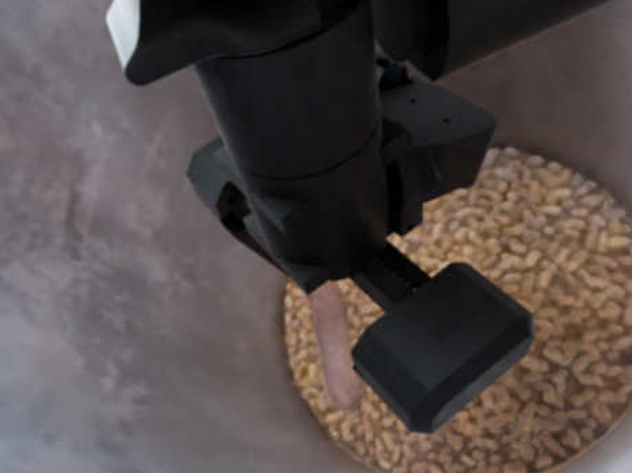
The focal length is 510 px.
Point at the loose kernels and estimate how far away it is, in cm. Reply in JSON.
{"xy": [631, 283], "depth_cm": 32.0}
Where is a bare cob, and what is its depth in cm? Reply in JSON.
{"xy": [339, 338], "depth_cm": 39.8}
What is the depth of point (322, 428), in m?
0.391
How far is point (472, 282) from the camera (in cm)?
19.7
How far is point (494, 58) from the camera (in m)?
0.309
